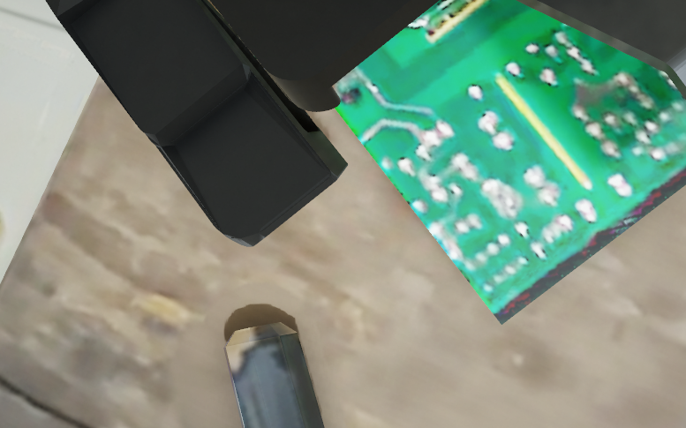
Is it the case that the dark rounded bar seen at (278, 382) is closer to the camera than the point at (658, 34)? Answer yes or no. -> No.
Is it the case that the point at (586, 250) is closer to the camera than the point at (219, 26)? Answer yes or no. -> No.
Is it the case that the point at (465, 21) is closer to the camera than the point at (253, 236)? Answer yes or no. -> No.
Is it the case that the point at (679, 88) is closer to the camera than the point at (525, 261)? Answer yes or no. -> Yes.
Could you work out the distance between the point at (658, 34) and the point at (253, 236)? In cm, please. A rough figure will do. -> 7 cm.
